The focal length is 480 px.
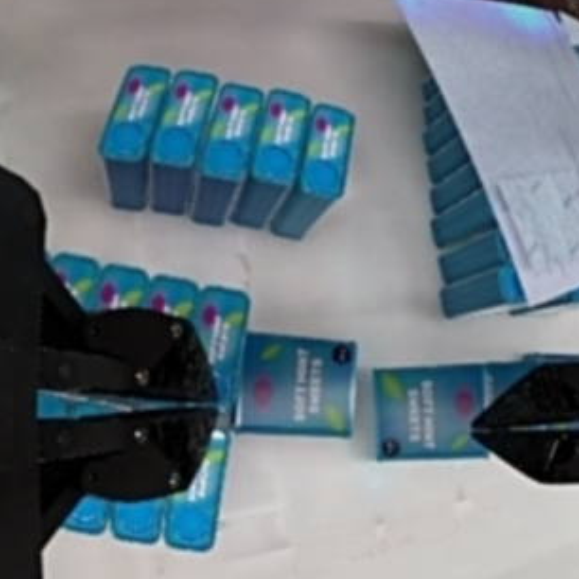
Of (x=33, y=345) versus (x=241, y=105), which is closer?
(x=33, y=345)

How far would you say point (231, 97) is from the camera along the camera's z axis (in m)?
0.358

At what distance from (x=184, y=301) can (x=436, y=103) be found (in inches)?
14.14

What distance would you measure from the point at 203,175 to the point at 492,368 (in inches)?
11.73

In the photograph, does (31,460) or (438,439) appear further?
(438,439)

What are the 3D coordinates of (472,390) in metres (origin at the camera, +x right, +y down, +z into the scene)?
(0.154, 0.082, 0.380)

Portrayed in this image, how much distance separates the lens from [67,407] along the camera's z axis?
0.923ft

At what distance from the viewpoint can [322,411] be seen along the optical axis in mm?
386

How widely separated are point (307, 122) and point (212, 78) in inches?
3.23

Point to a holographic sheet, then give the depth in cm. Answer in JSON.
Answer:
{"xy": [475, 67], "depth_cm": 42.9}

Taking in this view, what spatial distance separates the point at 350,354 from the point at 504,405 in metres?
0.194

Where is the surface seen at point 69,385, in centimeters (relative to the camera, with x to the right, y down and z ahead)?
(-5.2, 1.9, 10.5)

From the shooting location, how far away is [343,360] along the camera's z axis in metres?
0.400

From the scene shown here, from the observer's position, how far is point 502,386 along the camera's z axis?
1.322 ft

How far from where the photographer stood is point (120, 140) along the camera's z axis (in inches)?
13.10

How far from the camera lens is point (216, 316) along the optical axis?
320 millimetres

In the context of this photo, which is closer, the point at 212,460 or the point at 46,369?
the point at 46,369

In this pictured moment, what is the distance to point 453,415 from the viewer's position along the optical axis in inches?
14.99
